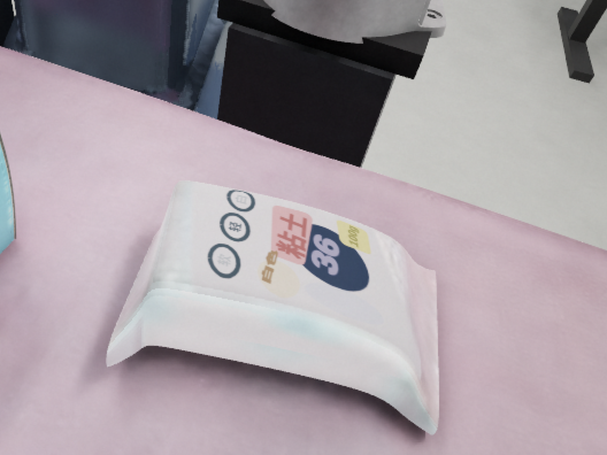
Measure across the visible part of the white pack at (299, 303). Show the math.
Real span ≈ 13.3 cm
Opposite edges: (139, 270), (437, 333)
Apparent span = √((437 - 139)² + (333 - 270)²) = 305 px
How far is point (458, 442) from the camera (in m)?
0.219
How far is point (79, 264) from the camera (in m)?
0.259
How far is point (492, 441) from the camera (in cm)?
22.1
